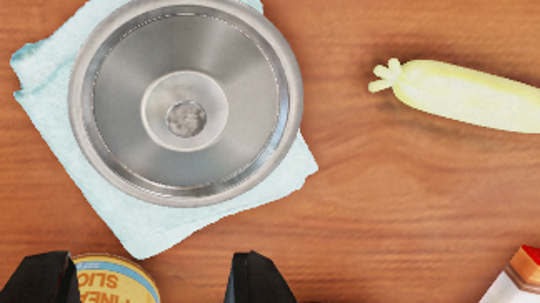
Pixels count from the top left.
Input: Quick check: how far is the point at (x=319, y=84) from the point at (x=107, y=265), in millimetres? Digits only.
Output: 137
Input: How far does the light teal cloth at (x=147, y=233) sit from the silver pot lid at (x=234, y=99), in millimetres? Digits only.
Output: 83
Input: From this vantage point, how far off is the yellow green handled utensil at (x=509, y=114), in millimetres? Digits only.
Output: 217
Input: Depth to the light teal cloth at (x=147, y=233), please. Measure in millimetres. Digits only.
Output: 234
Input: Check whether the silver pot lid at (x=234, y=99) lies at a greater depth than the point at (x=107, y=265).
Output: no
